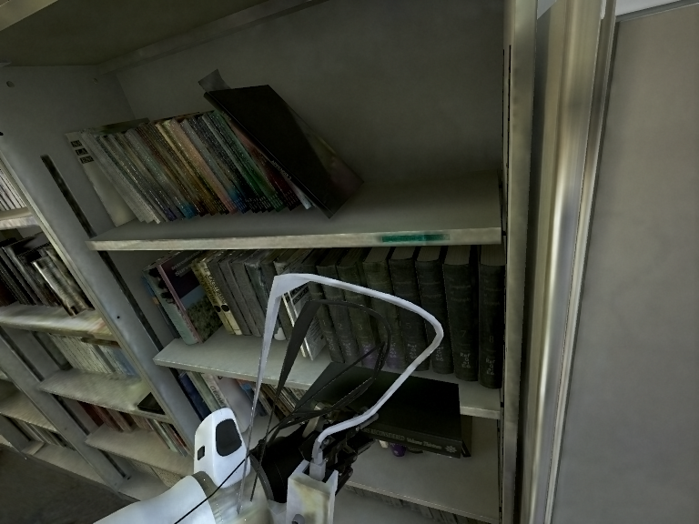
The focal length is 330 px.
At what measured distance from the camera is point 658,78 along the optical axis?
0.803 ft

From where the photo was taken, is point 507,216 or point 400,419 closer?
point 400,419

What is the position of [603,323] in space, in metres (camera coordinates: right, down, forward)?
(0.265, 0.064, 0.348)

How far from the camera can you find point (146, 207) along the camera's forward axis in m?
0.83

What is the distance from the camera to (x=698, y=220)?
27.8cm

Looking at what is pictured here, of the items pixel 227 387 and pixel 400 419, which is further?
pixel 227 387

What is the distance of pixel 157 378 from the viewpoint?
1.02 meters

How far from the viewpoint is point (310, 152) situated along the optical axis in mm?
698

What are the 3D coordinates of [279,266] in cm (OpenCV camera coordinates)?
(-17.2, 1.0, 82.5)

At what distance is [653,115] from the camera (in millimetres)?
256

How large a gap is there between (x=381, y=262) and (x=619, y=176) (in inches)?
16.00

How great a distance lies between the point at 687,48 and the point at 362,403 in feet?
1.57

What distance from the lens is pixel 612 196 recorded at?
0.29 meters

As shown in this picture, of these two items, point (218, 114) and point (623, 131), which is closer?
point (623, 131)

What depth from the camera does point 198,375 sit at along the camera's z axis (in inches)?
42.90

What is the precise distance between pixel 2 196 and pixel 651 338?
5.294 feet

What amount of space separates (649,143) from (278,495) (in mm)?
436
